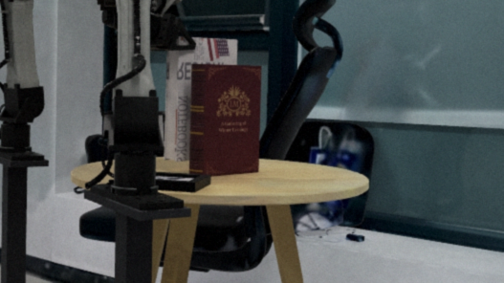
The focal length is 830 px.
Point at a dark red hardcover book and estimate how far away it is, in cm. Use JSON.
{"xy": [218, 147], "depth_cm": 165.9}
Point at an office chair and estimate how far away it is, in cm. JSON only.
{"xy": [304, 21], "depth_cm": 242.9}
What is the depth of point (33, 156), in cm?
170.1
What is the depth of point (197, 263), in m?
2.511
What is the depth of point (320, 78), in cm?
242.5
